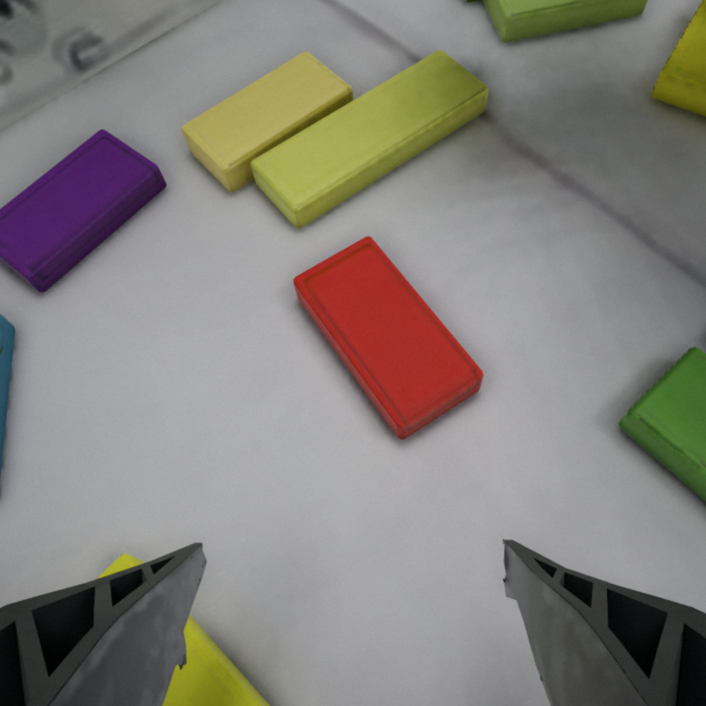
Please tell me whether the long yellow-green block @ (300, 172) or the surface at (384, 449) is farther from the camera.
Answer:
the long yellow-green block @ (300, 172)
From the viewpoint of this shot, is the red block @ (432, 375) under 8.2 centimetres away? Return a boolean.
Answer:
false
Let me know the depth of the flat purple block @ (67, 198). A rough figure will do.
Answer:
23 centimetres
